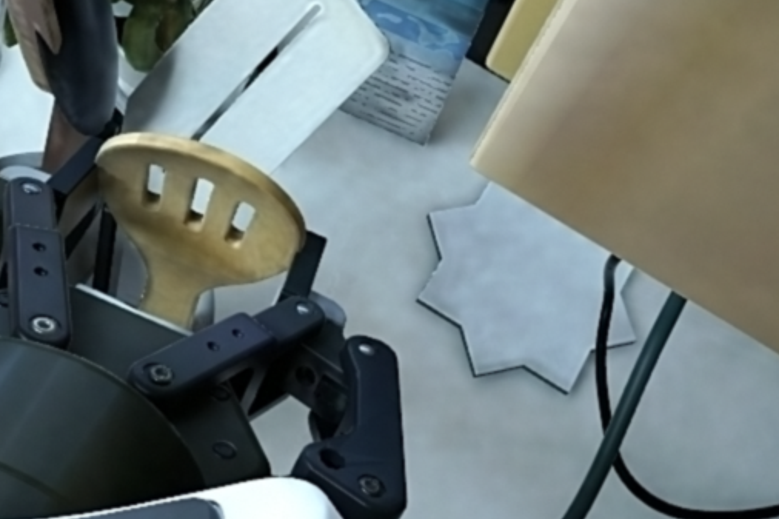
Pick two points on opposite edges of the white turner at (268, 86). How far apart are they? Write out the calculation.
True size ≈ 6.5 cm
Endpoints: (195, 20), (315, 129)
Size in the image = √((315 − 195)² + (129 − 20)²) = 162 px
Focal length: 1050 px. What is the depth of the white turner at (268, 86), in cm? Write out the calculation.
Depth = focal length × true size ÷ size in the image = 1050 × 6.5 ÷ 162 = 42.1 cm
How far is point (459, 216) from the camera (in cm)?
66.1
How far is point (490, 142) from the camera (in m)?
0.187
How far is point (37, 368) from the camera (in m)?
0.172
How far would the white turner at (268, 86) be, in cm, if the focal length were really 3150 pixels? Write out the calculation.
Depth = focal length × true size ÷ size in the image = 3150 × 6.5 ÷ 162 = 126.4 cm
